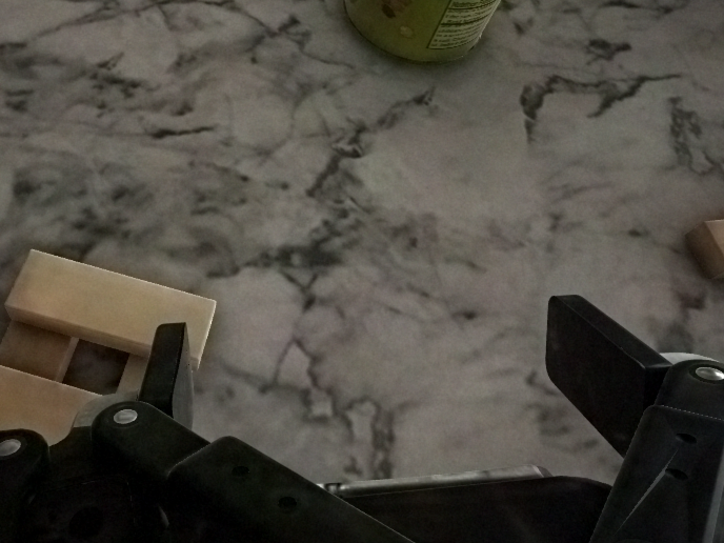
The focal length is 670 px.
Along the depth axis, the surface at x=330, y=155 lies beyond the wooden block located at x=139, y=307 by 9 centimetres.
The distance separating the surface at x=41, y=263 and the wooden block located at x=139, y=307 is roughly 4 centimetres.
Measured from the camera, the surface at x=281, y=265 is 30 centimetres away.
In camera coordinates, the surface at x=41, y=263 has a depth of 24 centimetres.
